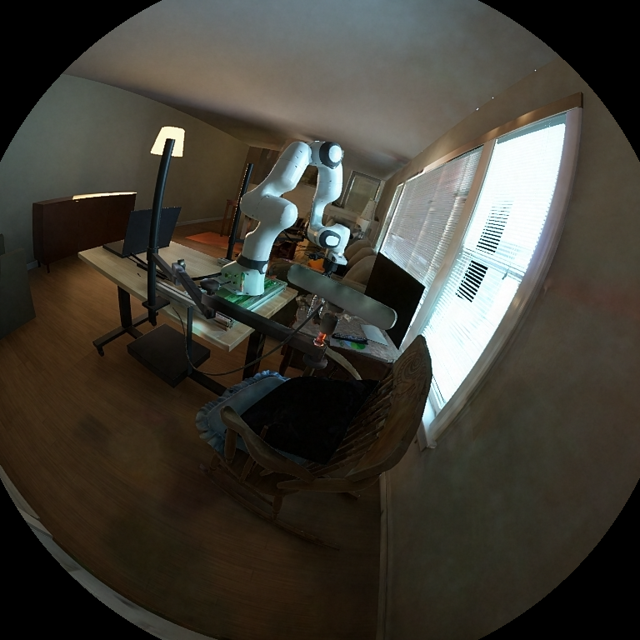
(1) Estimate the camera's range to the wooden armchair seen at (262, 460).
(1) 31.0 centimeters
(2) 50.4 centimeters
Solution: (2)
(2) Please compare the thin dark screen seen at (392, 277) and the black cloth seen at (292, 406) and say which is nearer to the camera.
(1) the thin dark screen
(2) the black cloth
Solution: (2)
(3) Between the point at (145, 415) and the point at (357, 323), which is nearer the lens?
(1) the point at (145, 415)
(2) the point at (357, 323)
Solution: (1)
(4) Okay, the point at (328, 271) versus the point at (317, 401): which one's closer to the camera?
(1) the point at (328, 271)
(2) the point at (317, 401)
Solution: (2)
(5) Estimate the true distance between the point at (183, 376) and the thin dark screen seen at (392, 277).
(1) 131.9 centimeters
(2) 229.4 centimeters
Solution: (1)
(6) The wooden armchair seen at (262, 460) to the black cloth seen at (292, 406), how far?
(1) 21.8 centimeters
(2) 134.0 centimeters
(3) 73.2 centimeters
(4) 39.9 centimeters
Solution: (1)
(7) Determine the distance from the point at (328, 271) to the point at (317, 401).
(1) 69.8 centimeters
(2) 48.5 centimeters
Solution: (1)
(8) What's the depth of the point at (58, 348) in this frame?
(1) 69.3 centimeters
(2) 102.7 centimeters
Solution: (2)
